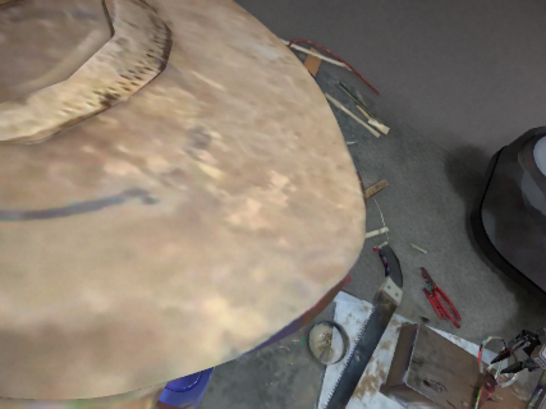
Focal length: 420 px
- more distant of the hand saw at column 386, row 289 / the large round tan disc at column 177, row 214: the hand saw
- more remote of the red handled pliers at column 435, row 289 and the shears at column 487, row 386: the red handled pliers
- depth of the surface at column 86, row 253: 39.3 cm
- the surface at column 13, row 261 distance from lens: 37.0 cm
